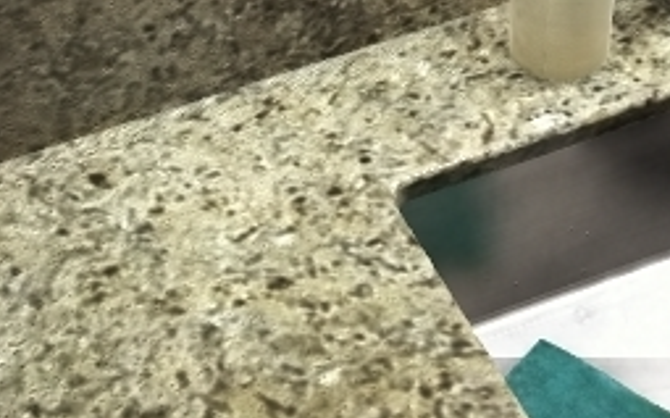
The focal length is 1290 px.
[INFO] the spot at pixel [348, 266] depth from viewpoint: 28.0 inches.
[INFO] the spot at pixel [164, 245] range from camera: 28.8 inches.
[INFO] depth reading for the spot at pixel [337, 319]: 27.0 inches.
[INFO] dist the spot at pixel [80, 122] to the spot at pixel [164, 245]: 4.5 inches.
